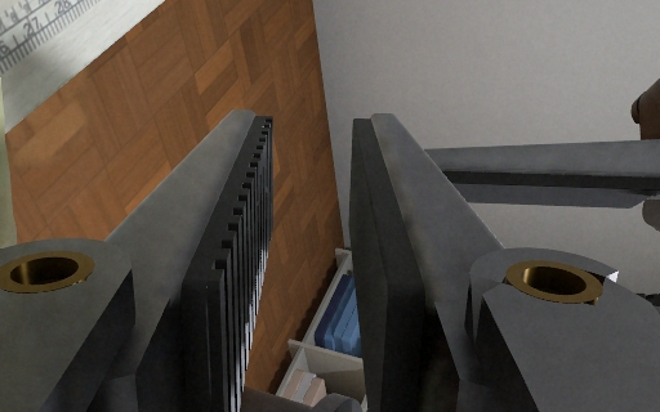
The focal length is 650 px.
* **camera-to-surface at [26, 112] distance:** 351 millimeters
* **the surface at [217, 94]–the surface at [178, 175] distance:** 1967 millimeters
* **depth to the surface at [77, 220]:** 1513 millimeters
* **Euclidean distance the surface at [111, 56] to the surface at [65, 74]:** 1235 millimeters
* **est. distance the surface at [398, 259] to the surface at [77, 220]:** 1574 millimeters
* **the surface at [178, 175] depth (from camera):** 75 millimeters
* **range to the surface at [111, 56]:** 1519 millimeters
